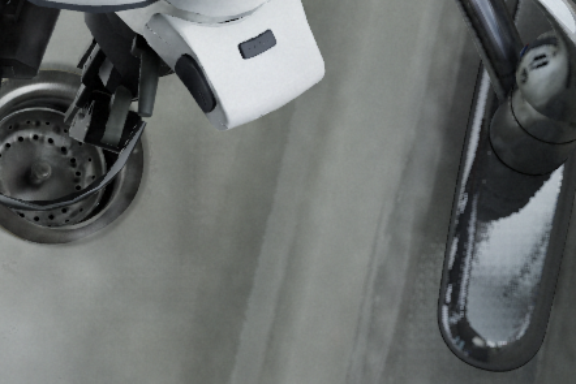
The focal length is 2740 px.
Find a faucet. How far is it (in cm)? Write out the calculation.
Pixel: (490, 267)
Endpoints: (452, 208), (566, 235)
Apparent size = sqrt((566 - 452)^2 + (235 - 208)^2) = 117 px
Real size ≈ 6.3 cm
Distance from the camera = focal length * real size / apparent size = 2740 * 6.3 / 117 = 147.5 cm
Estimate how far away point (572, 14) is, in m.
1.351
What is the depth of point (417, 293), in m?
1.443
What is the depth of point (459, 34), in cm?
151.0
